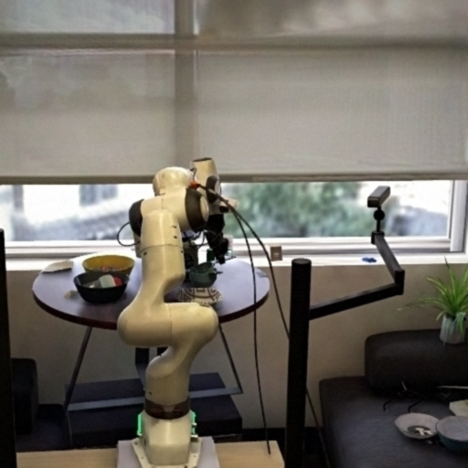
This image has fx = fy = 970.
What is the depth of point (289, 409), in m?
2.225
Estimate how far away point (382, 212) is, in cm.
267.6
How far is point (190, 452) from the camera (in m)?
2.501
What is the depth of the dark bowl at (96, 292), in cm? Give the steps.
Real span: about 15.2 cm
Edges: (76, 287), (125, 287)
Span in the image = 125 - 76 = 49 px
Depth = focal length * real span / span in the image = 970 * 15.2 / 49 = 300.9 cm
